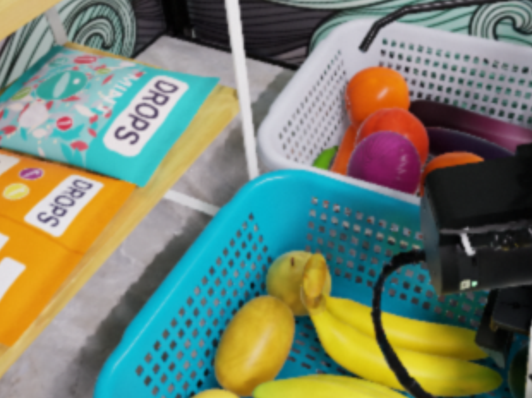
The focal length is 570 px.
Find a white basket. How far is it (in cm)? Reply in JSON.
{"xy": [352, 30], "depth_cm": 65.9}
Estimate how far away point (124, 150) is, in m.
0.409
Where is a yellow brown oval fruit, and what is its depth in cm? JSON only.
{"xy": [258, 321], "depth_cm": 45.1}
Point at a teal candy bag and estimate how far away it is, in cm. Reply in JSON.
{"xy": [66, 126], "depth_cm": 41.8}
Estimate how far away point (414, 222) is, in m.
0.464
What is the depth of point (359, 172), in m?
0.540
